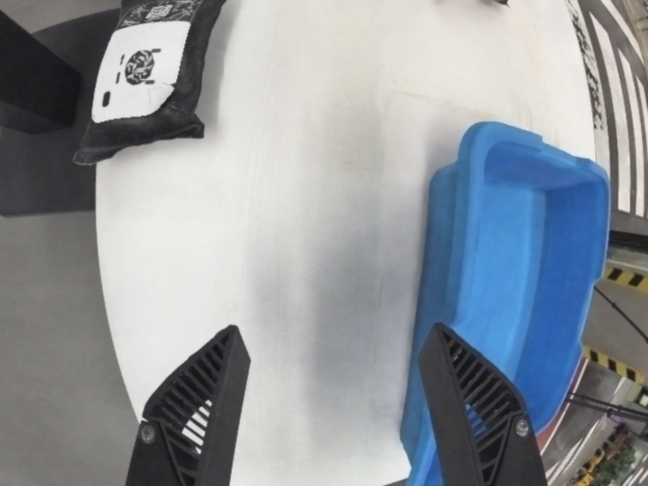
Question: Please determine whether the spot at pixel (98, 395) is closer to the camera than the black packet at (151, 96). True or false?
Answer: False.

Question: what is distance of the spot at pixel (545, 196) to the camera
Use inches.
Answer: 10.1 inches.

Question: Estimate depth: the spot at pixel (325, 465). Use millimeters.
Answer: 237 millimeters.

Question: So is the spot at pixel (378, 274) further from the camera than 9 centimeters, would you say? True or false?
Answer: True.

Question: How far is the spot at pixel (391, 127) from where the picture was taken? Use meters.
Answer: 0.199 meters.

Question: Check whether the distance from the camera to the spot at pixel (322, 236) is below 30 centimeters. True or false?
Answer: True.

